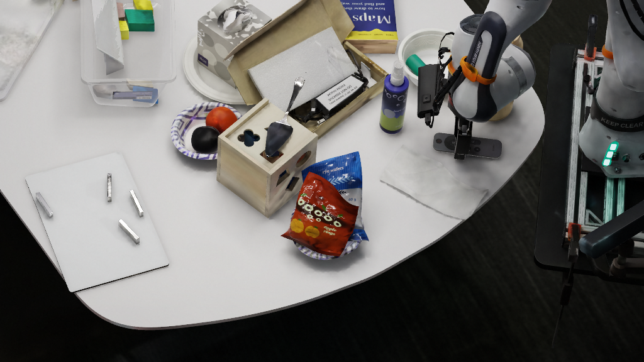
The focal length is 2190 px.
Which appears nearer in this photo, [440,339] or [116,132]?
[116,132]

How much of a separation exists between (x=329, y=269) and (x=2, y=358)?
3.554 feet

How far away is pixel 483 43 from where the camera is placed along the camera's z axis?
4.089 meters

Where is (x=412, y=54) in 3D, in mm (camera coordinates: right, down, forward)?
(190, -263, 4566)

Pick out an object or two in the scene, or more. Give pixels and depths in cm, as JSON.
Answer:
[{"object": "red snack bag", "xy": [322, 211], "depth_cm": 426.9}, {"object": "white cloth", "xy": [430, 188], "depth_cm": 442.5}, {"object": "wooden shape sorter box", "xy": [258, 181], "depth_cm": 429.5}, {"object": "dark grey remote", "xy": [483, 144], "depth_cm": 449.5}, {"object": "small whiteboard", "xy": [81, 208], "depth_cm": 434.1}, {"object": "green block", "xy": [142, 21], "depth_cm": 461.9}]

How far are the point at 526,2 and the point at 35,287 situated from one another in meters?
1.656

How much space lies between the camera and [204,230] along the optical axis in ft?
14.213

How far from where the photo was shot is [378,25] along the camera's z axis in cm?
462.9

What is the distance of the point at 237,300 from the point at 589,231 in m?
0.714

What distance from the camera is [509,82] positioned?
13.763ft

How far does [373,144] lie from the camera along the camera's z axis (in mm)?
4490

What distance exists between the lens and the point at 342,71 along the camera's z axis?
455.3cm

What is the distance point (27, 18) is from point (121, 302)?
2.465ft

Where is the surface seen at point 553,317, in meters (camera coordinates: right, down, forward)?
(0.549, 0.325, 5.193)

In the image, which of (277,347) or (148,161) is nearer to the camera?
(148,161)

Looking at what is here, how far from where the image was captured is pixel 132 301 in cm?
421.9

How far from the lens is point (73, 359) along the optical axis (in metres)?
5.045
